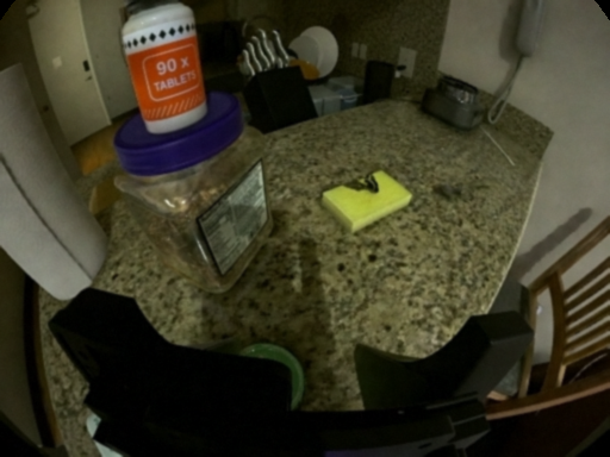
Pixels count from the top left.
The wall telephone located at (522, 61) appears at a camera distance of 0.425 m.
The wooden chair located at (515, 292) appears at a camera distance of 0.602 m.
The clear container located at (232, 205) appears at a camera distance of 0.212 m.
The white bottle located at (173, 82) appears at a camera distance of 0.127 m.
